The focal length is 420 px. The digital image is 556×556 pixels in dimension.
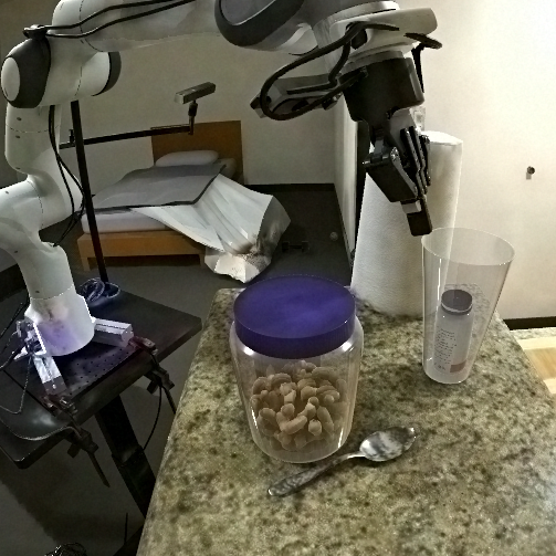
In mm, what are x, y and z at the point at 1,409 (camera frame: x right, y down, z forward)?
(-629, 294, 780)

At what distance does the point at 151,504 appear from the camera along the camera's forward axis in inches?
14.84

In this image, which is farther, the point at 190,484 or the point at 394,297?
the point at 394,297

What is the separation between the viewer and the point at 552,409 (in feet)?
1.425

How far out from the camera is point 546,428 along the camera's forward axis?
41.0cm

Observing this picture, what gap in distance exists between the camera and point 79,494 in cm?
136.1

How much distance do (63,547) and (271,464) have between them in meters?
1.293

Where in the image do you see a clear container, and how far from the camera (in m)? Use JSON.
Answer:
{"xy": [310, 399], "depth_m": 0.358}

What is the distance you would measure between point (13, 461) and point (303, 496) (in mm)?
625

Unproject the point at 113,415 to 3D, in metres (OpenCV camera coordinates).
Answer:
(-0.416, 0.340, 0.964)

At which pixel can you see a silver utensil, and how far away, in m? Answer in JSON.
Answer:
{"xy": [392, 443], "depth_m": 0.426}

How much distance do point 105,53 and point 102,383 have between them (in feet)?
2.204

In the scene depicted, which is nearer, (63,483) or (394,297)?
(394,297)

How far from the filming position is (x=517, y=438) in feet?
1.333

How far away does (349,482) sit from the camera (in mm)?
389

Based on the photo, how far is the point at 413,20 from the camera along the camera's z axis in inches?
10.82

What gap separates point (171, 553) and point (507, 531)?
1.036ft

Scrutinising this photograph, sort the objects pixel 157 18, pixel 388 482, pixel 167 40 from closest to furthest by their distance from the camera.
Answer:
pixel 388 482
pixel 157 18
pixel 167 40

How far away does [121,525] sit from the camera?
4.112ft

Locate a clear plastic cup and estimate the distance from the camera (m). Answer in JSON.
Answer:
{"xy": [465, 320], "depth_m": 0.439}
